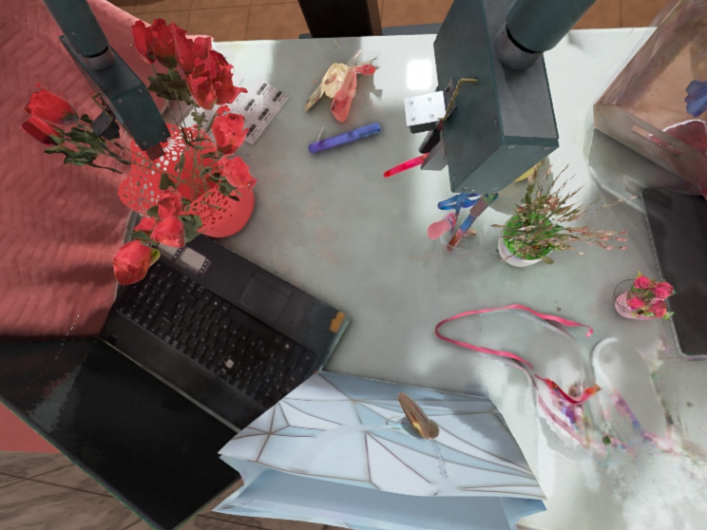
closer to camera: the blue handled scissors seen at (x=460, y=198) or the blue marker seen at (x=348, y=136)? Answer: the blue handled scissors
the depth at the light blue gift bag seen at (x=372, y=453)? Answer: 38.3 cm
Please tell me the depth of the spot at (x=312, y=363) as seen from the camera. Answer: 64.8 cm
